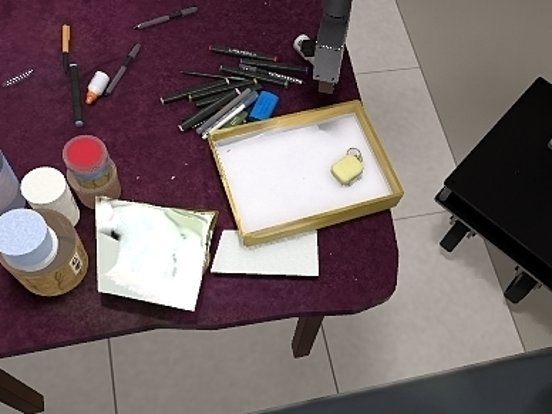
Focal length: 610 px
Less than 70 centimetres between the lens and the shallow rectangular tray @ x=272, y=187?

No

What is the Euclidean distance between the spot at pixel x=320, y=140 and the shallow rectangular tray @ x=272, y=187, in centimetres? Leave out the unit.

14.5

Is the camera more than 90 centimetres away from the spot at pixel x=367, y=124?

Yes

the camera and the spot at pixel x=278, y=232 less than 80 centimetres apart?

No

